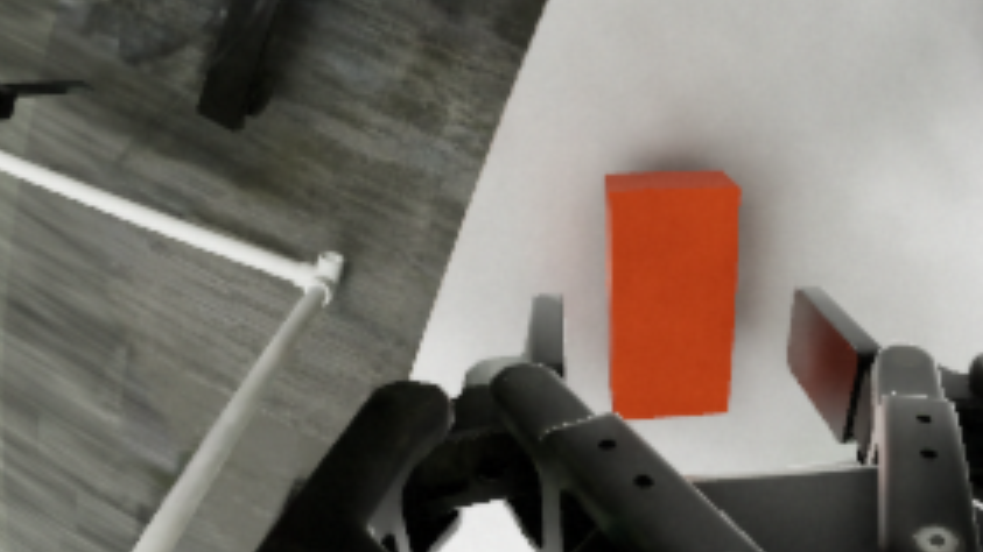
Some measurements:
Query: Is the separation between the orange toy brick near [680, 351] and the tool tip below 3.2cm? Write 1 for yes and 0 for no.
Result: 1
Query: Does the TCP fall short of the spot at [662, 54] after 1.7cm along its heading? Write 1 for yes and 0 for no.
Result: 1
Query: For the fingers to point straight at the spot at [662, 54], how much horizontal and vertical travel is needed (cm)? No need to be exact.
Result: 0 to the left, then 6 up
